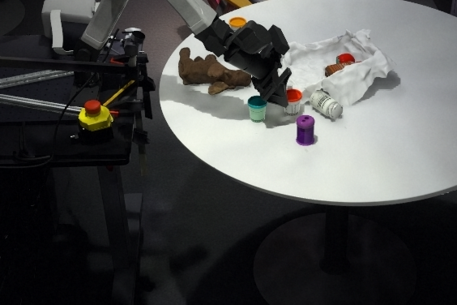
The distance between the camera and the purple container located at (302, 137) comes out to 2.21 meters.
The picture puts the white plastic bottle located at (315, 99) at a depth of 2.32 meters.
In reality, the stop button located at (92, 118) is 0.09 meters wide.
The range from the camera to the stop button located at (92, 118) is 2.18 meters.
